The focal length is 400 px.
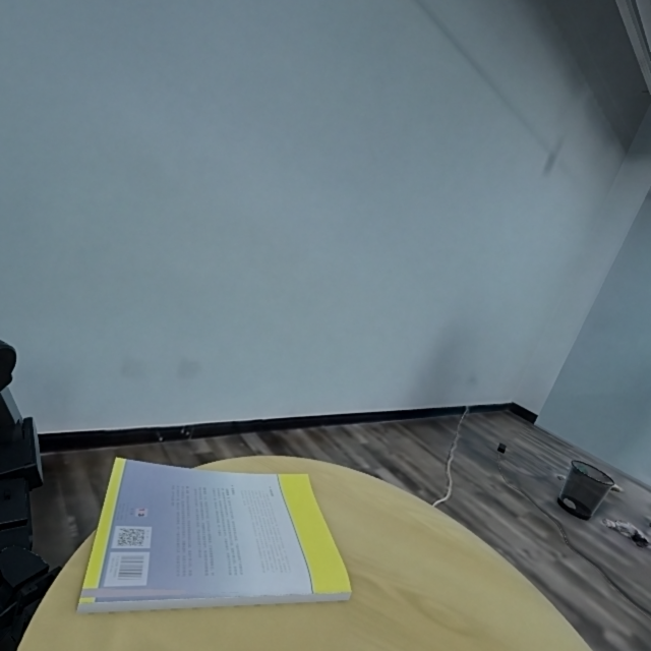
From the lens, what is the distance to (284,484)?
56.5cm

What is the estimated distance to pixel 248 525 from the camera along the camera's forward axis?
470 millimetres

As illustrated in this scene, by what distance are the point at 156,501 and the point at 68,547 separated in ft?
3.287

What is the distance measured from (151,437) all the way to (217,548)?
4.871 feet

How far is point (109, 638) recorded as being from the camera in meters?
0.324

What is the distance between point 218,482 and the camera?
528mm

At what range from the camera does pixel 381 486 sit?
2.217 feet

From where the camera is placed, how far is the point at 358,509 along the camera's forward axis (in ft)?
1.955

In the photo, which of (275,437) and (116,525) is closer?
(116,525)

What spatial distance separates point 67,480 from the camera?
4.593 ft

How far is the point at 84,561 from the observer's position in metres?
0.377

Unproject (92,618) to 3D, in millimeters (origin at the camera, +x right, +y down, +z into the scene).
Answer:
(-195, 245, 333)

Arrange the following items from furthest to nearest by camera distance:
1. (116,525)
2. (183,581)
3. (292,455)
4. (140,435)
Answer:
(292,455) → (140,435) → (116,525) → (183,581)

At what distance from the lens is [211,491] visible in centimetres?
50.8

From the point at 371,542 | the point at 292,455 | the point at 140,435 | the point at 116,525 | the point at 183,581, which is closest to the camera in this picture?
the point at 183,581

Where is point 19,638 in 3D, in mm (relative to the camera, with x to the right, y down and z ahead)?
(-489, 500, 637)

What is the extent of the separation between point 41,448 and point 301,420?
123.2cm

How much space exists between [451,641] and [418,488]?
1.806 meters

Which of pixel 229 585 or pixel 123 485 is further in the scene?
pixel 123 485

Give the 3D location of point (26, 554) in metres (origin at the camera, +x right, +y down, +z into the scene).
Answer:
(-0.523, 0.402, 0.698)

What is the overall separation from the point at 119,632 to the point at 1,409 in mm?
607

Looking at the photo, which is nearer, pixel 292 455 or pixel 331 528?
pixel 331 528

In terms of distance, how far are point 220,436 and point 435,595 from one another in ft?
5.371
